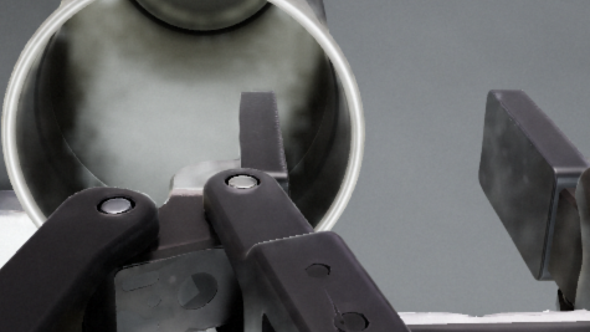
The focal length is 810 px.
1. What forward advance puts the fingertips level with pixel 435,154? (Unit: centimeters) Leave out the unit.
24.2
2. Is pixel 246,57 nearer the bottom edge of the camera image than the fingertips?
no
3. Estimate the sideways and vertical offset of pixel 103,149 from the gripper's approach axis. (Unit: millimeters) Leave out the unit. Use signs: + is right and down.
-68, 40
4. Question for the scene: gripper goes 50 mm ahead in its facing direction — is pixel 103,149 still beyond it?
yes
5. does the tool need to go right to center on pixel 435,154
yes
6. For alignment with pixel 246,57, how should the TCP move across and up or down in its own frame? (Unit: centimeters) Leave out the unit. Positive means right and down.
-2.0, 5.4
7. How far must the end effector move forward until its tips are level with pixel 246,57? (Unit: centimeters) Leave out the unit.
19.5
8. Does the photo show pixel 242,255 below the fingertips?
yes
